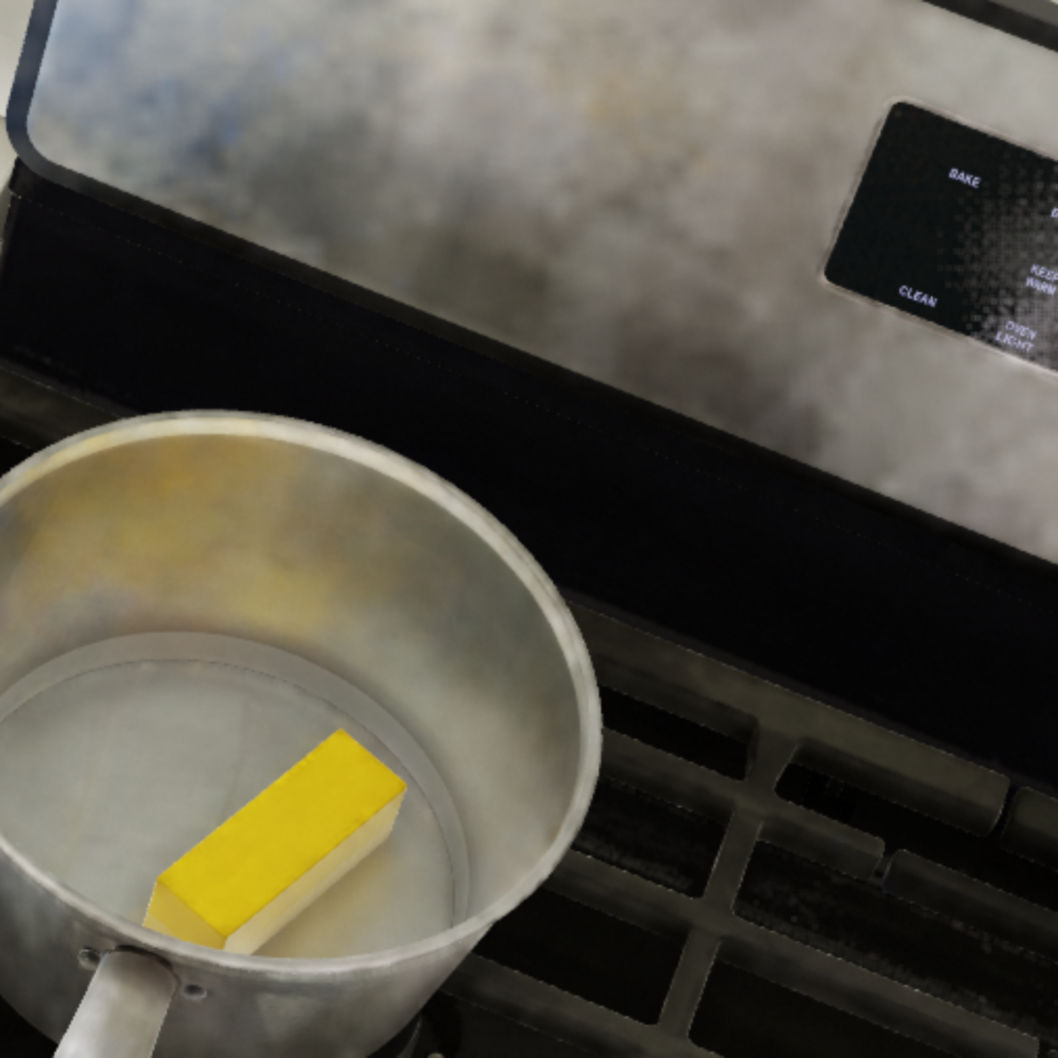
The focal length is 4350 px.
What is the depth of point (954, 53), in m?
1.227
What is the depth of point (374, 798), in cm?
126.2
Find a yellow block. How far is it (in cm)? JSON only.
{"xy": [320, 837], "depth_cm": 125.0}
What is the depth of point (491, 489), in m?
1.409
